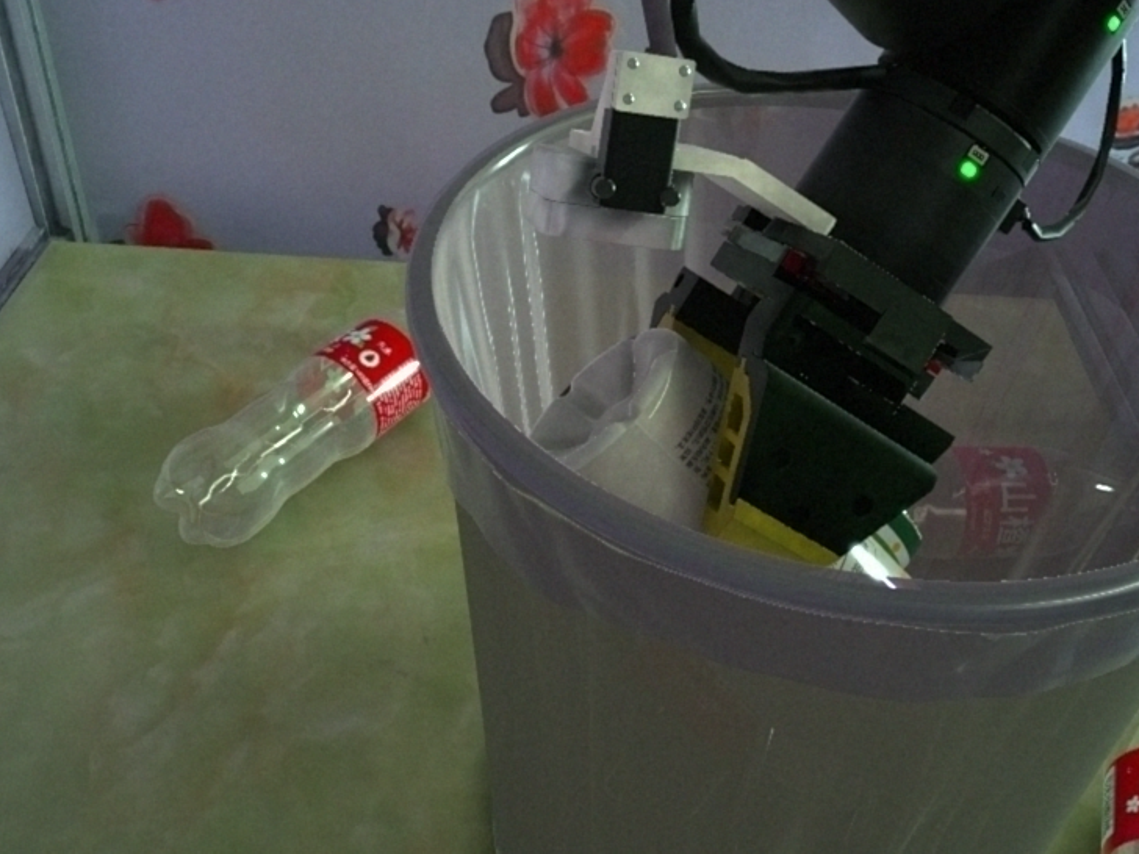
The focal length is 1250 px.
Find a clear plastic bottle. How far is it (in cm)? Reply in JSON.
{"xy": [252, 471], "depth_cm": 62.6}
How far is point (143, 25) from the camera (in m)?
0.85
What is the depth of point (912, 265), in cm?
35.0
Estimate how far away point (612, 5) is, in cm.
83.9
